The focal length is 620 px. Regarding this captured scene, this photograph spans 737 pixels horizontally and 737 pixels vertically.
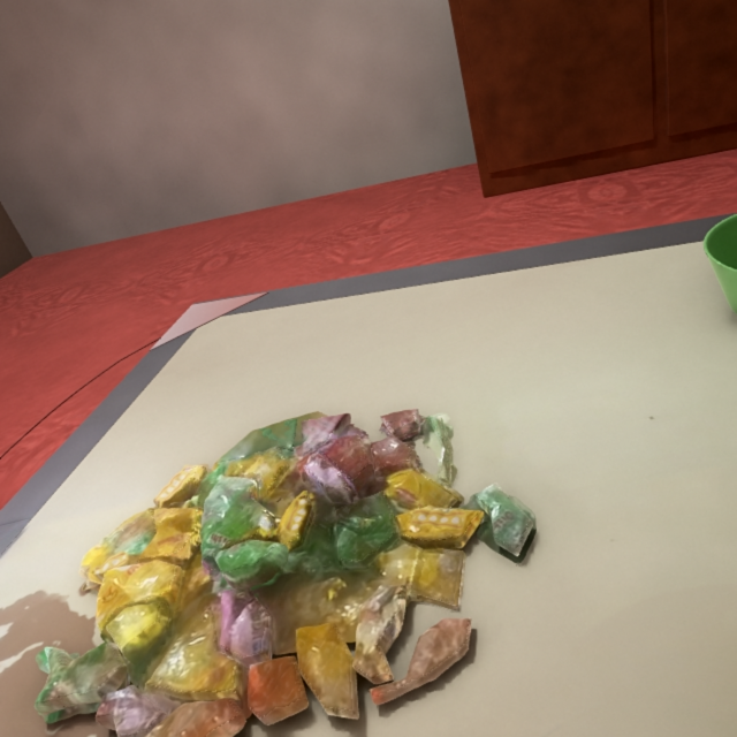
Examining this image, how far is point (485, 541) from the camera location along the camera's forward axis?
9.67 inches

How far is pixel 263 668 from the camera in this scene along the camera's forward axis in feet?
0.701

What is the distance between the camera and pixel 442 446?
0.989 ft

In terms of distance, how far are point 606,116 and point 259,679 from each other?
6.450ft

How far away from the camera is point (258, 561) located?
235 mm

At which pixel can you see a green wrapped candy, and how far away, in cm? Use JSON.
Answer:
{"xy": [502, 531], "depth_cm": 23.9}

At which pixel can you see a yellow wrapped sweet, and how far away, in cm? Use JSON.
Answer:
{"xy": [130, 587], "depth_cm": 24.9}

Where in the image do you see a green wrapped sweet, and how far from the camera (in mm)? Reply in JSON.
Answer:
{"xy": [361, 552], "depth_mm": 248}

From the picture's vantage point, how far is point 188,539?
265mm

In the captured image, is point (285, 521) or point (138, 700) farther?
point (285, 521)

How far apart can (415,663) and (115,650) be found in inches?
4.61

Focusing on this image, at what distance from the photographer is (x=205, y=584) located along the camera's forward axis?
25.1 cm

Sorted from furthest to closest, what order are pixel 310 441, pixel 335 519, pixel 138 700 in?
pixel 310 441, pixel 335 519, pixel 138 700

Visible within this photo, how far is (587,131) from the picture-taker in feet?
6.103

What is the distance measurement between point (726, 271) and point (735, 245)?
5.5cm

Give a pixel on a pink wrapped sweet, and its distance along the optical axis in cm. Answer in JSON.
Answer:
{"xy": [314, 424], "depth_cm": 32.8}

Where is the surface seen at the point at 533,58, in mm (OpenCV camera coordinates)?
(473, -888, 1782)

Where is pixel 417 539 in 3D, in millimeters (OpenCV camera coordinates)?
(19, 68, 246)

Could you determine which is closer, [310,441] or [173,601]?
[173,601]

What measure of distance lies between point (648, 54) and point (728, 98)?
0.843 feet

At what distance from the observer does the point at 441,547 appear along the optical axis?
246mm
